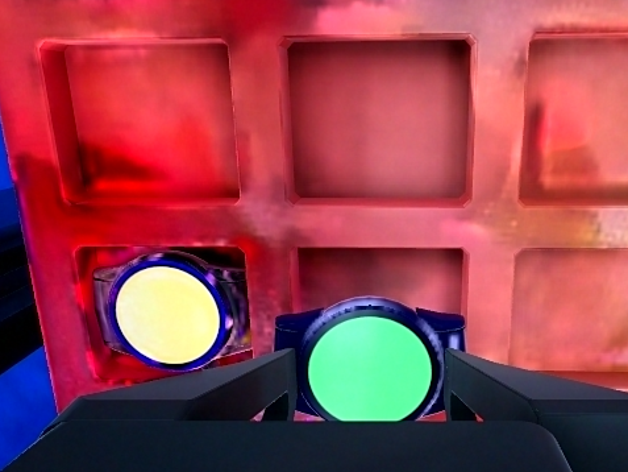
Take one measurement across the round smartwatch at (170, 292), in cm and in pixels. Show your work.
True span ≈ 4.2 cm
Endpoints: (167, 250), (176, 371)
Span in the image = √((176 - 167)² + (371 - 250)²) = 121 px
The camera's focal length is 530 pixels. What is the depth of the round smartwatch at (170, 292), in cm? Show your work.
Depth = focal length × true span / span in the image = 530 × 4.2 / 121 = 18.4 cm
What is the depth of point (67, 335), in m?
0.176
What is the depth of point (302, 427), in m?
0.070
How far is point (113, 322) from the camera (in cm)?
17.5
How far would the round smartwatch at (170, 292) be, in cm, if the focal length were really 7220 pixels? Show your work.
Depth = focal length × true span / span in the image = 7220 × 4.2 / 121 = 250.6 cm
